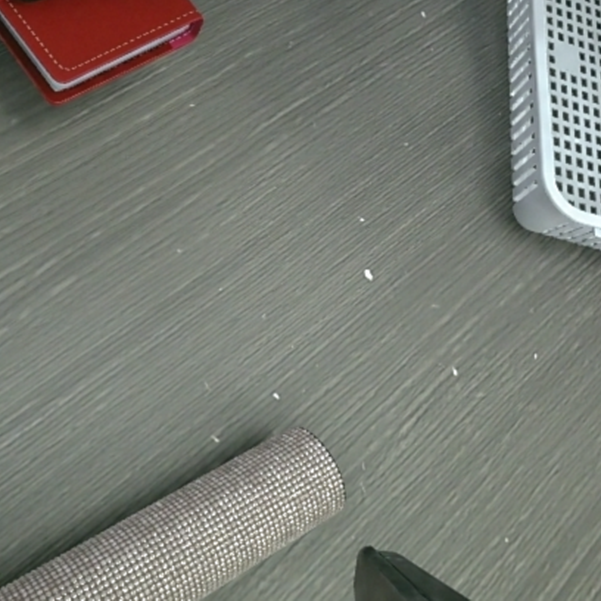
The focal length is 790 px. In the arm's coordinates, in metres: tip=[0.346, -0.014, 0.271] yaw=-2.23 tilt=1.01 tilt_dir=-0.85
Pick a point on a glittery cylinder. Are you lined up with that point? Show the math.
Glittery cylinder: at (180, 560)
Going straight down, the gripper lands at: (25, 544)
Gap right in the image: about 0.050 m
Gap up in the image: about -0.006 m
Image right, in the arm's axes = (cos(yaw), sin(yaw)) = (cos(-2.23), sin(-2.23)) = (-0.612, -0.790)
Image up, in the arm's axes = (-sin(yaw), cos(yaw)) = (0.790, -0.612)
Move = gap right * image right + gap up * image up = 0.050 * (-0.612, -0.790) + (-0.006) * (0.790, -0.612) = (-0.035, -0.036) m
Goal = tip + move = (0.346, -0.014) + (-0.035, -0.036) = (0.311, -0.050) m
Distance to move = sqrt((-0.035)^2 + (-0.036)^2) = 0.050 m
Lined up (within 0.02 m)? 0.050 >= 0.02, so no
